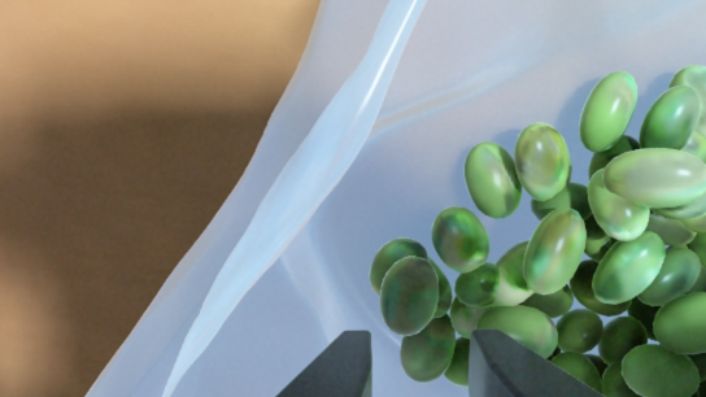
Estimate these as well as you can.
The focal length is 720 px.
Of the spot at [62, 326] and the shelled bean at pixel [397, 293], the lower depth value goes to the shelled bean at pixel [397, 293].
The z-distance from the camera to the spot at [20, 87] is 0.14 meters.
Of the spot at [17, 228] and the spot at [404, 295], the one in front from the camera's view is the spot at [404, 295].
Going straight from the shelled bean at pixel [397, 293] to the spot at [200, 183] covers 0.05 meters.
The spot at [235, 55] lies at roughly 0.13 meters from the camera.
